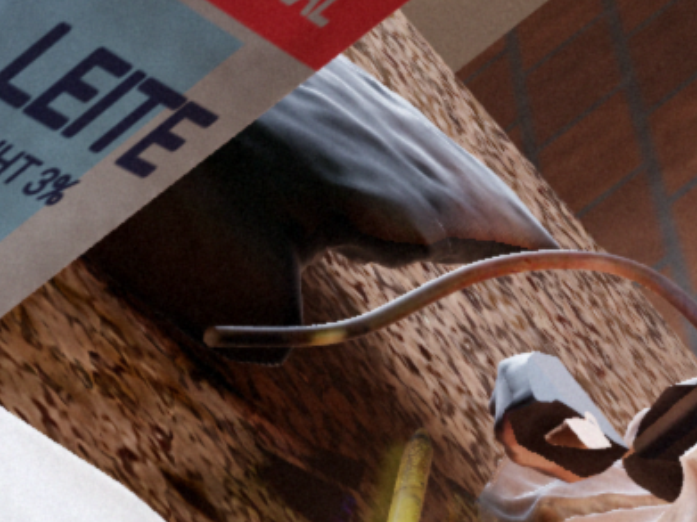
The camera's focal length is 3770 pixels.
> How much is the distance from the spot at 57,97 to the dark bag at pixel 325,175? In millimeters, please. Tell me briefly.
Close to 563 millimeters.
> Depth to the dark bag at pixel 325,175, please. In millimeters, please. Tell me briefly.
I'd say 1159 millimeters.
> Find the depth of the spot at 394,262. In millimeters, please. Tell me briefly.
Close to 1194 millimeters.
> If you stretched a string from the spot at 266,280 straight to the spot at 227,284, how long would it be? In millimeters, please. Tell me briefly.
About 14 millimeters.
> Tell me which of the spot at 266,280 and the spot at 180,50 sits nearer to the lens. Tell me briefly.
The spot at 180,50 is closest.
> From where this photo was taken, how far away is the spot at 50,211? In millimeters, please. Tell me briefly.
I'd say 624 millimeters.
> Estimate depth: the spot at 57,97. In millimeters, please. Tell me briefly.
I'd say 597 millimeters.
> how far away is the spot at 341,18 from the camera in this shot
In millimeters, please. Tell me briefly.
621 millimeters, roughly.
